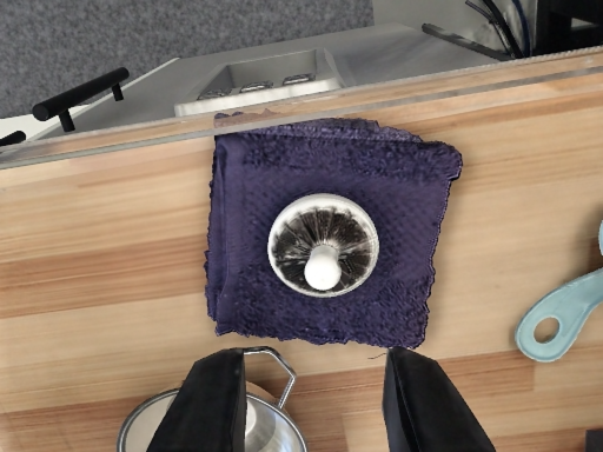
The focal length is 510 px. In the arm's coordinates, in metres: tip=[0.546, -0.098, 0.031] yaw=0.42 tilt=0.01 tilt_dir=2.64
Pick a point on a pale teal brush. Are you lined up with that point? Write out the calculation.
Pale teal brush: pixel (575, 300)
Going straight down, the gripper lands at: (312, 272)
Gap right in the picture: about 0.128 m
Gap up in the picture: about -0.043 m
Picture right, in the arm's axes = (cos(yaw), sin(yaw)) = (cos(0.42), sin(0.42)) = (0.913, 0.408)
Picture up, in the arm's axes = (-sin(yaw), cos(yaw)) = (-0.408, 0.913)
Move = gap right * picture right + gap up * picture up = 0.128 * (0.913, 0.408) + (-0.043) * (-0.408, 0.913) = (0.134, 0.013) m
New position = tip + move = (0.546, -0.098) + (0.134, 0.013) = (0.680, -0.085) m
Length of the move = sqrt(0.134^2 + 0.013^2) = 0.135 m
Lined up (within 0.02 m)? 0.135 >= 0.02, so no
